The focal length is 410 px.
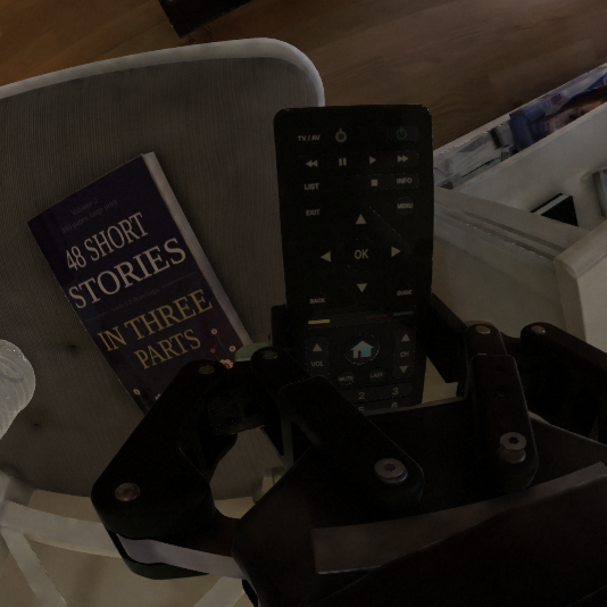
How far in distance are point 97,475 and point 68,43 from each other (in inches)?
29.52

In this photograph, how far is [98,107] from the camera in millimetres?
239

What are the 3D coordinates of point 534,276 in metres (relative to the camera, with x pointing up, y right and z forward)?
(0.012, 0.149, 0.238)

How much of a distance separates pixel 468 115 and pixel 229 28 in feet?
1.672

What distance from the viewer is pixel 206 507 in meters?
0.071

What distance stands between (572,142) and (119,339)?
0.576 meters

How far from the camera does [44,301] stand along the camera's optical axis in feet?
0.947

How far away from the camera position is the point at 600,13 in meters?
0.661

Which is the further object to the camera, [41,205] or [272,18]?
[272,18]

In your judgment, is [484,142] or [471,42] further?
[471,42]

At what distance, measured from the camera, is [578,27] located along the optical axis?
67.5 centimetres

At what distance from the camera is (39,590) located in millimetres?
277

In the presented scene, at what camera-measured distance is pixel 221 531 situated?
0.072 m

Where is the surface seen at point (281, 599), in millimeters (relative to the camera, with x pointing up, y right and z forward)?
(-45, -3, 52)

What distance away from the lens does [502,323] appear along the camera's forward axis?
346mm

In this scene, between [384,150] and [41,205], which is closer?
[384,150]

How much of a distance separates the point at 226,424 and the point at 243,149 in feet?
0.672

